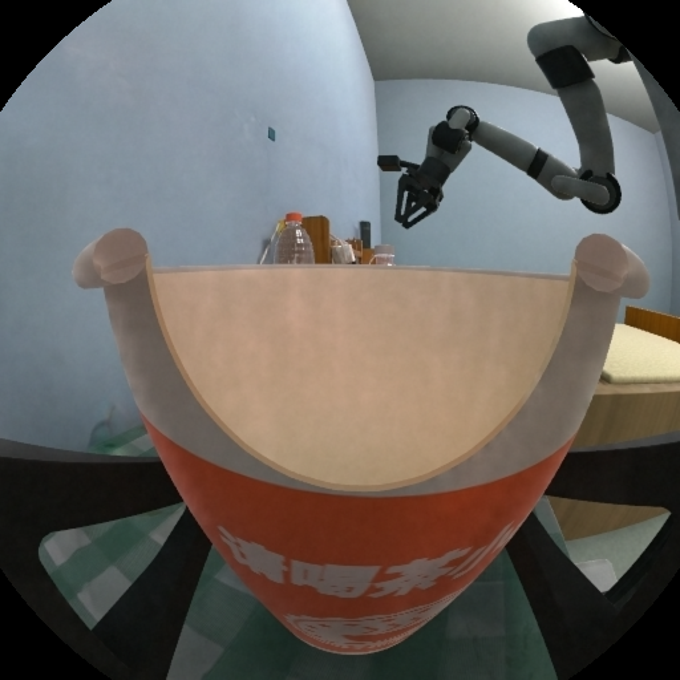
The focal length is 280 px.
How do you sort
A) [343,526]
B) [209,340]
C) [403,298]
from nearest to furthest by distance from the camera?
[343,526] < [209,340] < [403,298]

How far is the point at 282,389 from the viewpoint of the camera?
0.089 m

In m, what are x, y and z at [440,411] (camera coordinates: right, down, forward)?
(0.033, 0.023, 0.087)

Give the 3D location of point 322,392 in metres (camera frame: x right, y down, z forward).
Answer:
(-0.006, 0.018, 0.096)

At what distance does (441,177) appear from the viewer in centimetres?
43.4

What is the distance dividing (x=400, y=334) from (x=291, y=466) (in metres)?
0.060

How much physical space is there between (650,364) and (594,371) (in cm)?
114.7

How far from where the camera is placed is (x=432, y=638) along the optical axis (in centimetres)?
7.3

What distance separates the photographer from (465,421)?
7.9 cm

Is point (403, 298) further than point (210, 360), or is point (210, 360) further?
point (403, 298)

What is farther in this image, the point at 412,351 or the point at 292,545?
the point at 412,351

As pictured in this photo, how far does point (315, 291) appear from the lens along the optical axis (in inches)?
3.59

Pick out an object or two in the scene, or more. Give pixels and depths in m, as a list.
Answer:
- orange paper cup (421, 416): 0.091 m

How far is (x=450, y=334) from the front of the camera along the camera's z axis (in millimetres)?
84

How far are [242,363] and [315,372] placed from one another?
0.086 feet

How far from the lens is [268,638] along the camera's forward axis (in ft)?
0.247

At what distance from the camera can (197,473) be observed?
1.9 centimetres

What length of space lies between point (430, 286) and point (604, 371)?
848 mm
